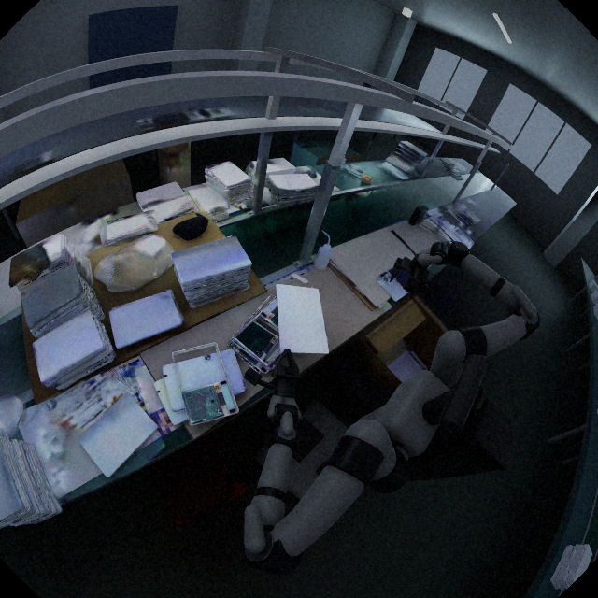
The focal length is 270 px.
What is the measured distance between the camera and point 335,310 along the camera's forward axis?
3.623 feet

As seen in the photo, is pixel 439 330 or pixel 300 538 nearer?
pixel 300 538

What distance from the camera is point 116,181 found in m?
1.452

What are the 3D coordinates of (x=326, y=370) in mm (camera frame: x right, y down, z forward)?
(182, 471, 1746)

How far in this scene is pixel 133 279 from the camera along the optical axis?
0.919m

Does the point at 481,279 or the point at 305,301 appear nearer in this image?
the point at 481,279

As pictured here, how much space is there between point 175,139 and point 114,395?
838 millimetres

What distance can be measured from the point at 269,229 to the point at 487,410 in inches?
46.58

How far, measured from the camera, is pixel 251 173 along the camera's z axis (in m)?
1.476

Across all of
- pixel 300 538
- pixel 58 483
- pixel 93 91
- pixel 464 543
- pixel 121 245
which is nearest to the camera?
pixel 93 91

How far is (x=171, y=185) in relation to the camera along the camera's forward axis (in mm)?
1325

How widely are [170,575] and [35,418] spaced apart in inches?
43.29

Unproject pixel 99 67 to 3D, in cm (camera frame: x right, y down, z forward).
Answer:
(-59.0, -68.4, 43.5)

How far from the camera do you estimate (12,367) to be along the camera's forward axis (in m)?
0.600

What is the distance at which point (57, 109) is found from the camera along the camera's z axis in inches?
6.64

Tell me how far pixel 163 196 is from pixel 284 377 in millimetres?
1164

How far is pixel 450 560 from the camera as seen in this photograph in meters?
1.028

